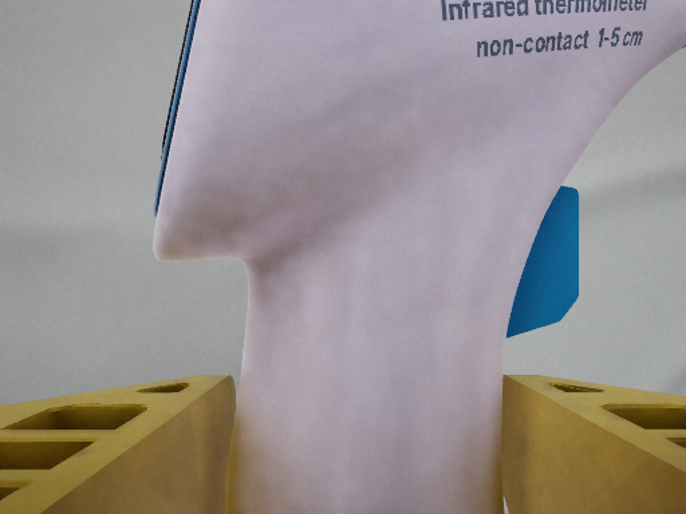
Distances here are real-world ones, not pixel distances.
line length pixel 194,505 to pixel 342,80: 2.0in
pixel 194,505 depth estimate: 2.6in
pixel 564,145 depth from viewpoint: 2.7in
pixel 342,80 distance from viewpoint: 2.0in
